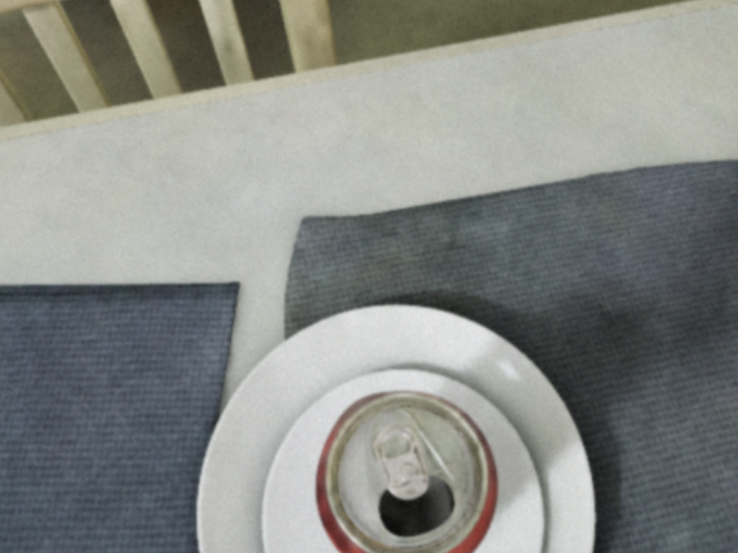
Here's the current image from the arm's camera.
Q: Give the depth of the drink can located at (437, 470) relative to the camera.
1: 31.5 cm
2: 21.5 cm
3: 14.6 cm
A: 2
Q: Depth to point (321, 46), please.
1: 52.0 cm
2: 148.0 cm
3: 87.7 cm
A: 1
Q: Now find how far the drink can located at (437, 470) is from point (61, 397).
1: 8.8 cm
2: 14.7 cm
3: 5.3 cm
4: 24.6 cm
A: 4
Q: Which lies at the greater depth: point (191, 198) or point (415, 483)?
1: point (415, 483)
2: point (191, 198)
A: 2
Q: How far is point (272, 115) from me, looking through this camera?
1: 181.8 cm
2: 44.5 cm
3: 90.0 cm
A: 2
